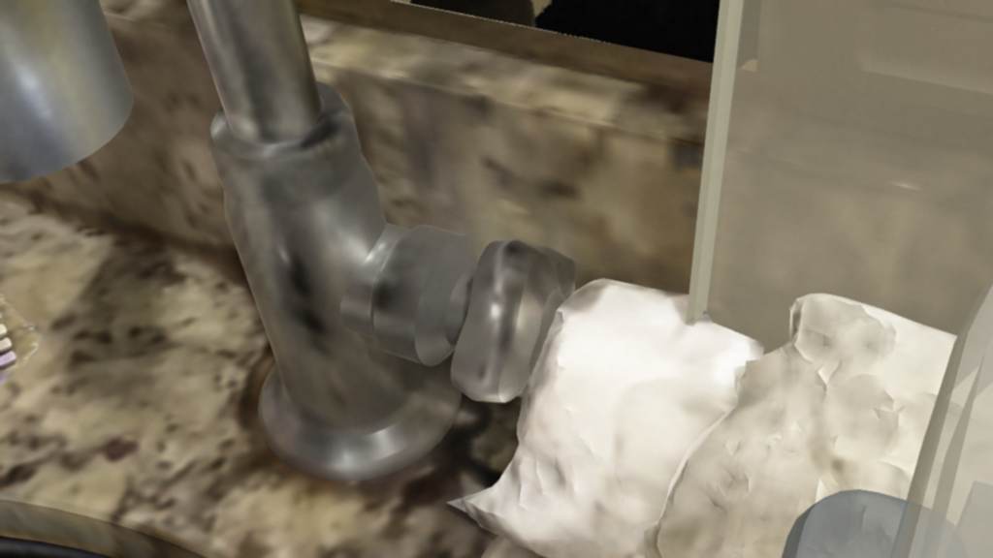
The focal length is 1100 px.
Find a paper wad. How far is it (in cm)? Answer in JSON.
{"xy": [595, 403], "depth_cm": 20.4}
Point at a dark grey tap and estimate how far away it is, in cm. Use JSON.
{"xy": [398, 324], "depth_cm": 23.1}
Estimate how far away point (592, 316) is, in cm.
22.7
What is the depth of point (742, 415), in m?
0.216
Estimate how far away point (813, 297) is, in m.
0.205
